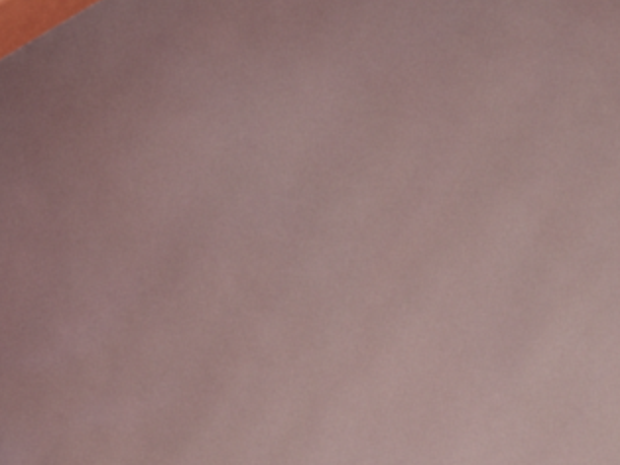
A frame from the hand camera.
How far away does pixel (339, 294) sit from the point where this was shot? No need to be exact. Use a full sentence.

From where the picture was taken, pixel (339, 294) is about 46 inches away.

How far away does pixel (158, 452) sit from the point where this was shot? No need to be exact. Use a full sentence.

From where the picture was taken, pixel (158, 452) is about 46 inches away.

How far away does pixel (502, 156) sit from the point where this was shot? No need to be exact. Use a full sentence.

From where the picture was taken, pixel (502, 156) is about 47 inches away.

